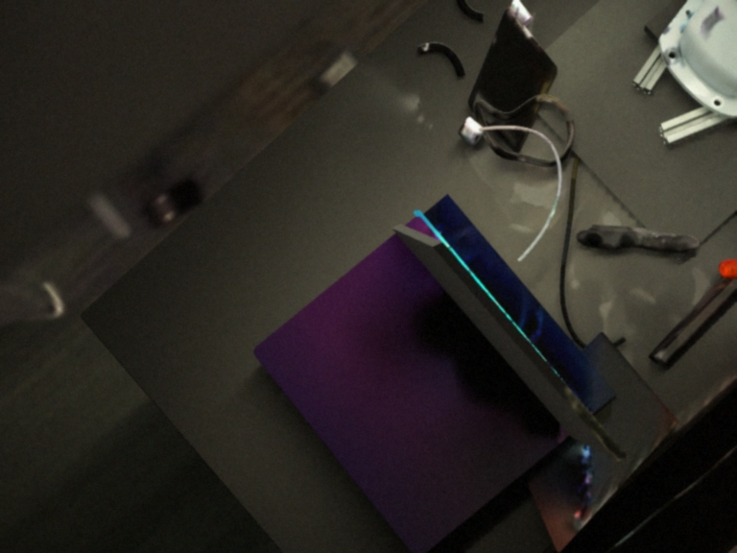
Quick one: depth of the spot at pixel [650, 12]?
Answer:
The estimated depth of the spot at pixel [650, 12] from the camera is 1.91 m.
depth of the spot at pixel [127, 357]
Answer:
The spot at pixel [127, 357] has a depth from the camera of 1.94 m.
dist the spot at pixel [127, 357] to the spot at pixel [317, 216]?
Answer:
Taking depth into account, the spot at pixel [127, 357] and the spot at pixel [317, 216] are 0.30 m apart.
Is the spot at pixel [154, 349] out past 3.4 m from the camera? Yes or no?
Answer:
no
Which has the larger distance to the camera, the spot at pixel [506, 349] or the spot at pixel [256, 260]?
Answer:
Ranking the spot at pixel [506, 349] and the spot at pixel [256, 260] by depth, the farther comes out as the spot at pixel [256, 260].
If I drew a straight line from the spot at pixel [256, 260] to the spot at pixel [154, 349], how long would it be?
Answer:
The 3D distance between the spot at pixel [256, 260] and the spot at pixel [154, 349] comes to 0.17 m.
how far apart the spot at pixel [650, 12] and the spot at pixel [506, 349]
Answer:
The distance of the spot at pixel [650, 12] from the spot at pixel [506, 349] is about 0.52 m.
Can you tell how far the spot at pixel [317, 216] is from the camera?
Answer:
From where the picture was taken, the spot at pixel [317, 216] is about 1.94 m away.
